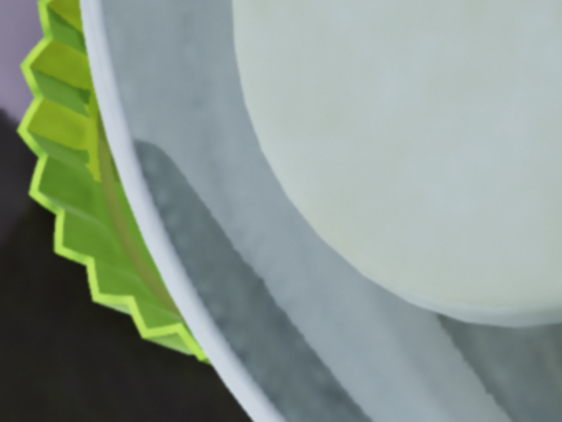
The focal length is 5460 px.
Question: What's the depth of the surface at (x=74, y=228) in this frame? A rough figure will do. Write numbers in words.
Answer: seventy-seven centimetres

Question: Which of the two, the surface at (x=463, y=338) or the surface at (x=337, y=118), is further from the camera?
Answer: the surface at (x=463, y=338)

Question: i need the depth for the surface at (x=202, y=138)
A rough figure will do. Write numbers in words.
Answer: sixty-three centimetres

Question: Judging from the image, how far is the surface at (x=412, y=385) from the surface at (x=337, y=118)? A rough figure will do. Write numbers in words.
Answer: seven centimetres

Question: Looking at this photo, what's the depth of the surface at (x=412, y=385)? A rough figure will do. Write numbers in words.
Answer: sixty-four centimetres

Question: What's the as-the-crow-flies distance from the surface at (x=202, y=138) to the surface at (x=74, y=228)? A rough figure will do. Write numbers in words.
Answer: fourteen centimetres

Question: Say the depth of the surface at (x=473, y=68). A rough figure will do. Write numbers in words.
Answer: fifty-seven centimetres

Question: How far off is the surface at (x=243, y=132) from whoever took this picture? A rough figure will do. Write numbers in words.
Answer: sixty-four centimetres

